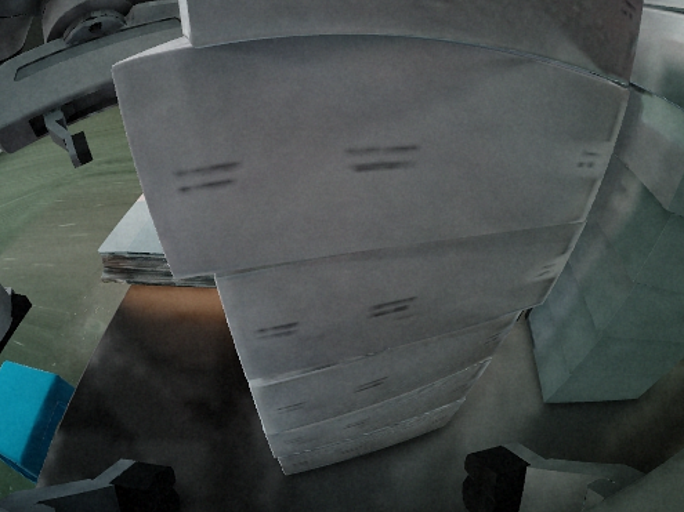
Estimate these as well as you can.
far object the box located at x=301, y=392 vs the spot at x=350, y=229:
The box located at x=301, y=392.
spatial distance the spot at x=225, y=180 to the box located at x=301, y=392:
5 inches.
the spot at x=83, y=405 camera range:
12 inches.
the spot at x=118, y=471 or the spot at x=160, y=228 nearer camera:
The spot at x=118, y=471.
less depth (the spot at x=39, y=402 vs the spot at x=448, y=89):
The spot at x=448, y=89.
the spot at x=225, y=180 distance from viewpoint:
3 inches.
